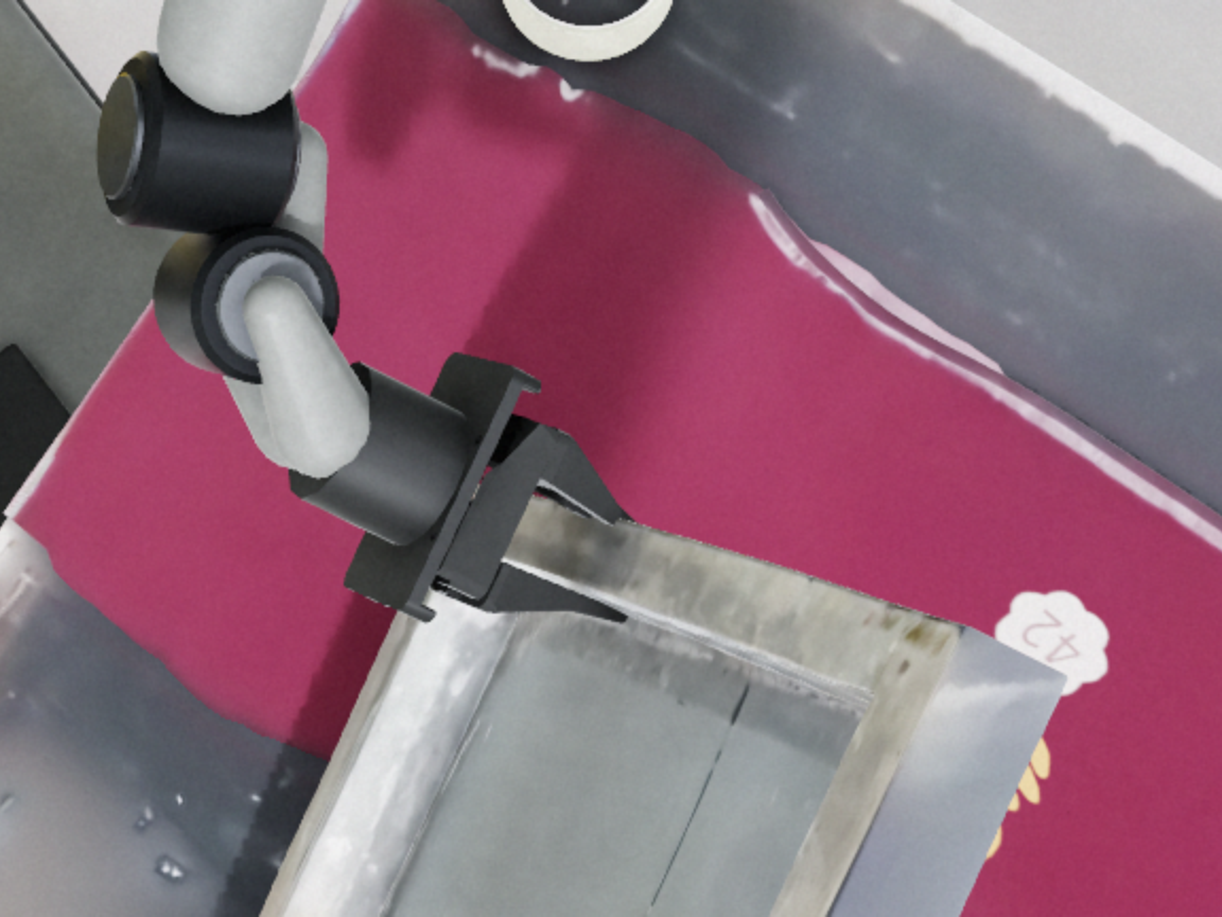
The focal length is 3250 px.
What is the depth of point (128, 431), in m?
1.52
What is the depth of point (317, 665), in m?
1.51
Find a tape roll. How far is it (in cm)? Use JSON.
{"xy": [612, 45], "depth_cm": 152.2}
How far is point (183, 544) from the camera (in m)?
1.52
